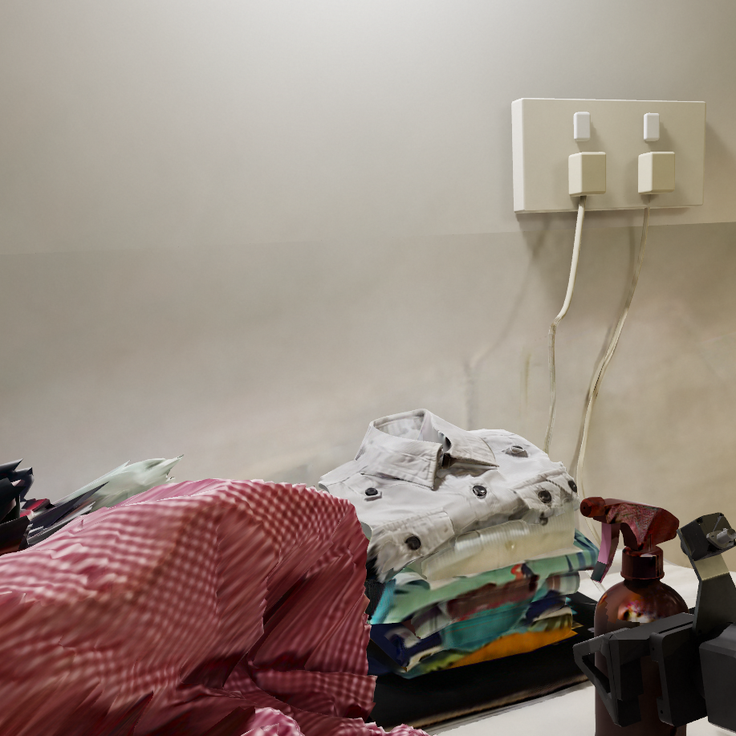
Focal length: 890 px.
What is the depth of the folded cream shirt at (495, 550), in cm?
82.6
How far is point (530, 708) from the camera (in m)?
0.79
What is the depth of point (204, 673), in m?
0.39
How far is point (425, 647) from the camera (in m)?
0.79
